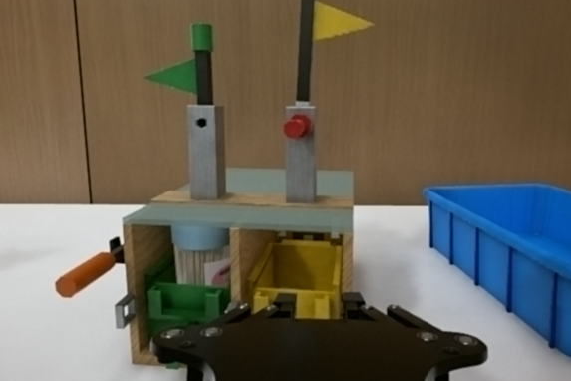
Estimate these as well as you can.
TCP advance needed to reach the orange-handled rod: 40 millimeters
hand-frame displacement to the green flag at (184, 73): left by 96 millimeters, up by 139 millimeters, forward by 84 millimeters
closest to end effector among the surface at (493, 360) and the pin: the pin
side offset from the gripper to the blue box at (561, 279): right by 168 millimeters
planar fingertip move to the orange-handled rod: left by 128 millimeters, up by 6 millimeters
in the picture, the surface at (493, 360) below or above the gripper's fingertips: below
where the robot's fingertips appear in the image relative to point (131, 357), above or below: above
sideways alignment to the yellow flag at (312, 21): left by 4 millimeters
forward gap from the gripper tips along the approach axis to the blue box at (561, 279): 92 millimeters
